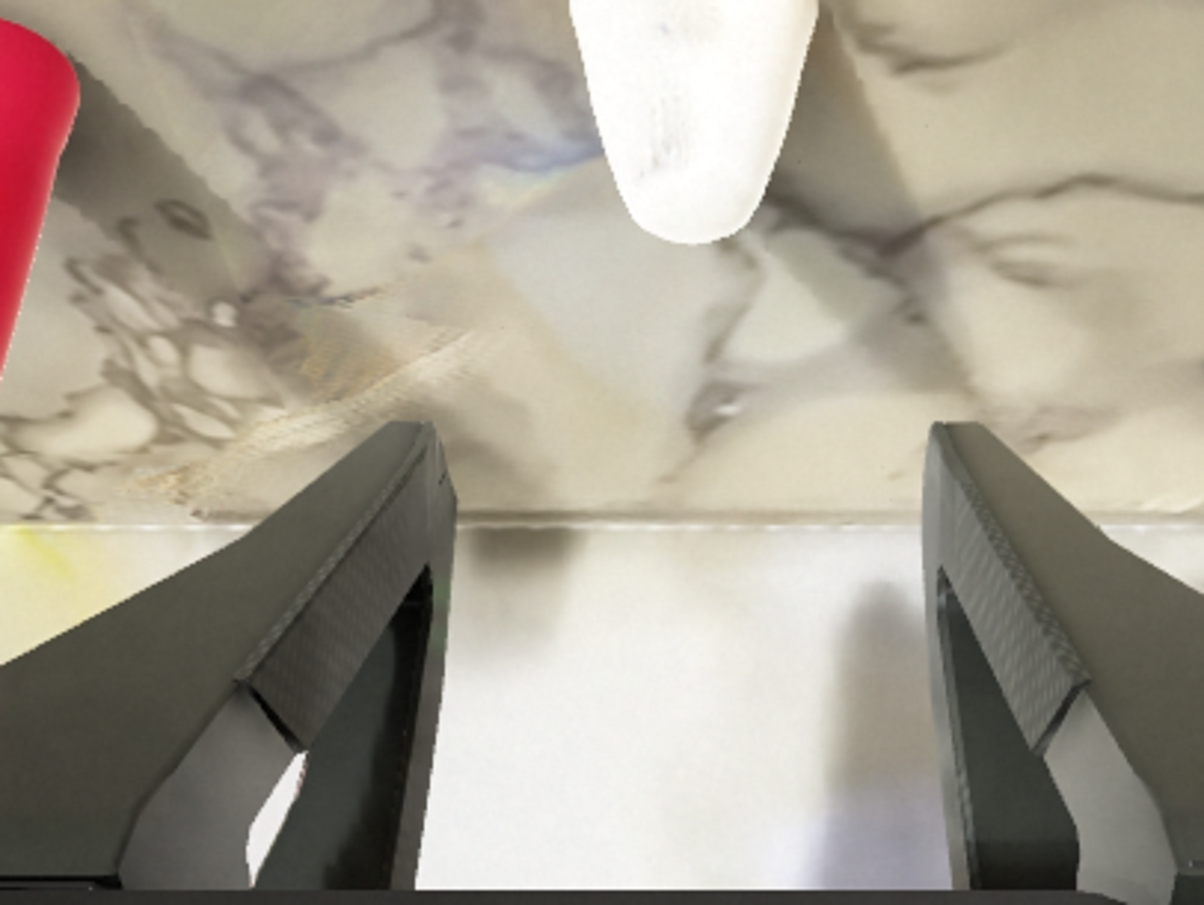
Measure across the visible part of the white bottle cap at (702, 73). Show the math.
True size ≈ 2.3 cm
Edge pixels: (590, 100), (806, 50)
Size in pixels = √((806 - 590)² + (100 - 50)²) = 222 px
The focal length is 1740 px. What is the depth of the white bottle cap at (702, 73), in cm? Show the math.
Distance = focal length × true size / size in pixels = 1740 × 2.3 / 222 = 18.0 cm
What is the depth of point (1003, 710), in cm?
14.6
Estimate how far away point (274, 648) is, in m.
0.11
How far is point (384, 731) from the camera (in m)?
0.14
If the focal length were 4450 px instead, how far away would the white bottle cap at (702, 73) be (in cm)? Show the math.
Distance = focal length × true size / size in pixels = 4450 × 2.3 / 222 = 46.1 cm
